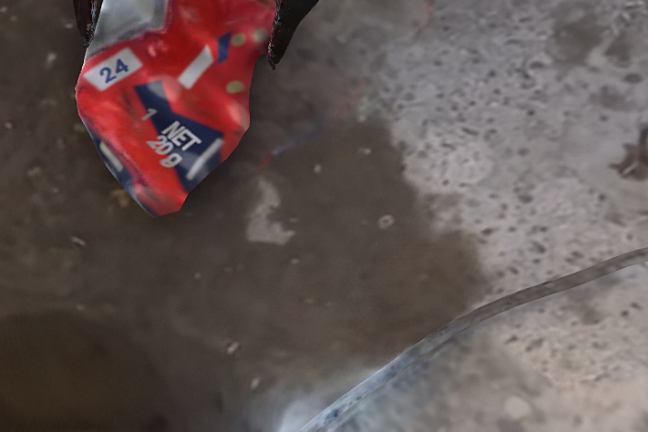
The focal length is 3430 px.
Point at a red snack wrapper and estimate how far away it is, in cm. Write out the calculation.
Pixel: (168, 138)
Edges: (85, 52), (249, 88)
Apparent span = √((249 − 85)² + (88 − 52)²) = 168 px
True span ≈ 6.9 cm
Depth = focal length × true span / apparent span = 3430 × 6.9 / 168 = 140.9 cm
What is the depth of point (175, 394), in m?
1.395
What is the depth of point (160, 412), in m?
1.403
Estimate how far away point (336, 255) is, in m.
1.399
